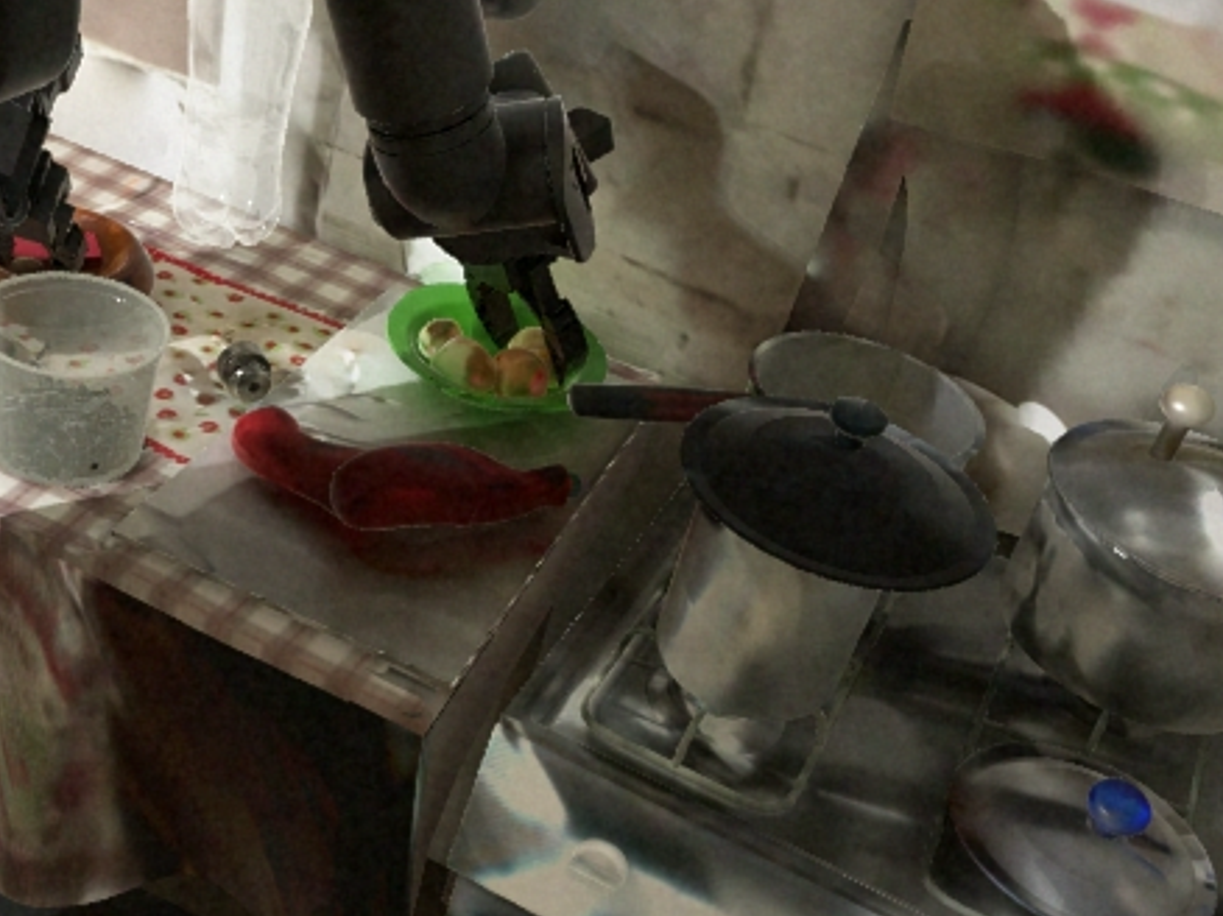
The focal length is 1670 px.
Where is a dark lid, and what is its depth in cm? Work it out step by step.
Position in the image: (769, 487)
Edge pixels: (695, 416), (988, 562)
Apparent span = √((988 − 695)² + (562 − 416)²) = 327 px
Actual span ≈ 21.0 cm
Distance = focal length × actual span / apparent span = 1670 × 21.0 / 327 = 107.2 cm
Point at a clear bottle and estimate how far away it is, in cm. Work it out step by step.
Position in the image: (258, 54)
Edge pixels: (190, 64), (295, 73)
Apparent span = √((295 − 190)² + (73 − 64)²) = 105 px
Actual span ≈ 9.8 cm
Distance = focal length × actual span / apparent span = 1670 × 9.8 / 105 = 155.9 cm
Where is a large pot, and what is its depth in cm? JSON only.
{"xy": [1093, 590], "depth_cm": 118.3}
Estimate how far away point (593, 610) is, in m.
1.242
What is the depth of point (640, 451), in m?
1.641
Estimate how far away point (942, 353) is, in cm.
141.1
